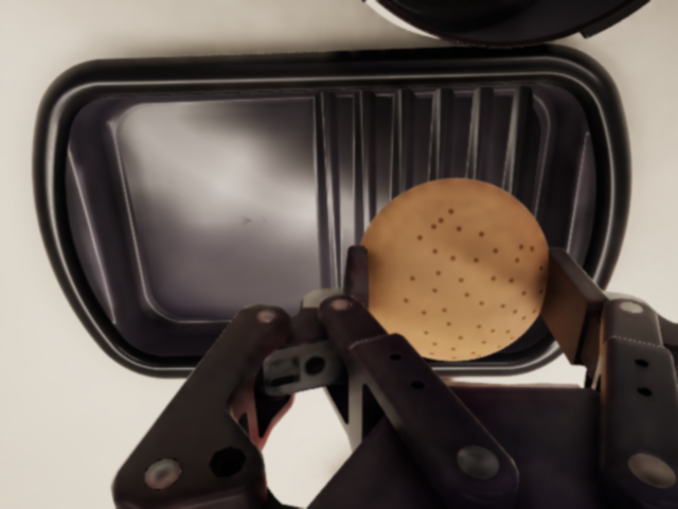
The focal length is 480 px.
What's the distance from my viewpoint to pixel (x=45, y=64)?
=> 8 inches.
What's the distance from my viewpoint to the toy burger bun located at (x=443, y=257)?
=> 6 inches.
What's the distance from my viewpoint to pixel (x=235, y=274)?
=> 10 inches.
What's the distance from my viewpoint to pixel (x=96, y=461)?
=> 12 inches.
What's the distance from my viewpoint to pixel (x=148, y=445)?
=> 3 inches.
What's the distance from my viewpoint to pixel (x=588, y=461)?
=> 3 inches.
